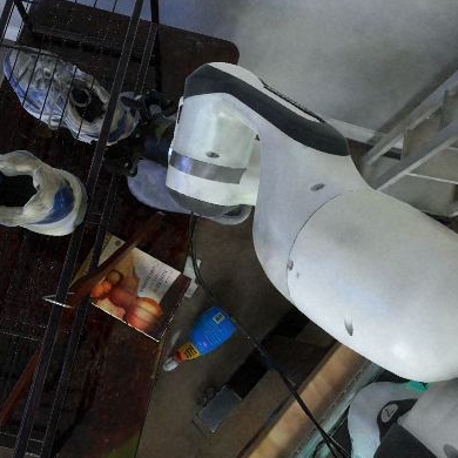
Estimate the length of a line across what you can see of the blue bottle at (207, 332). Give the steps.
Actual size: about 20.3 cm
Edge pixels: (180, 354), (227, 316)
Size in the image = sqrt((227 - 180)^2 + (354 - 316)^2) = 60 px
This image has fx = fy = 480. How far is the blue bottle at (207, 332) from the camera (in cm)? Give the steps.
Depth = focal length * actual size / size in the image = 480 * 20.3 / 60 = 162.4 cm
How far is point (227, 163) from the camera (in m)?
0.547
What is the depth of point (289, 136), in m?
0.400
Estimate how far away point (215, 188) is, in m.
0.553
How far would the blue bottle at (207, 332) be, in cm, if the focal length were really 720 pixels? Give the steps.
Depth = focal length * actual size / size in the image = 720 * 20.3 / 60 = 243.6 cm
